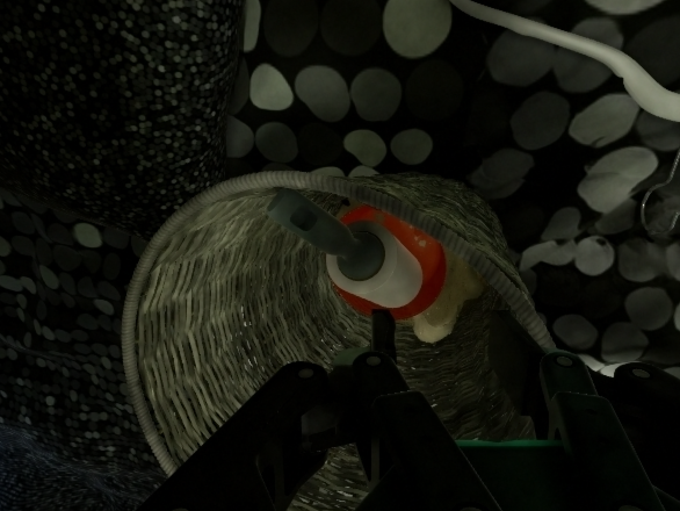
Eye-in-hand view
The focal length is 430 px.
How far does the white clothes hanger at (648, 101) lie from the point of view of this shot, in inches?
Approximately 12.5 inches.
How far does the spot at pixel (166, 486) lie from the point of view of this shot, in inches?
Approximately 3.2 inches.
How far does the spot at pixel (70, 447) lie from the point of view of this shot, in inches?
Approximately 33.5 inches.
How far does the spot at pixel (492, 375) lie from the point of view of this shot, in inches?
Approximately 13.6 inches.
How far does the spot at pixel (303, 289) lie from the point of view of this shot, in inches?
Approximately 18.0 inches.
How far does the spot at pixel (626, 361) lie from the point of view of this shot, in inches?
Approximately 16.2 inches.
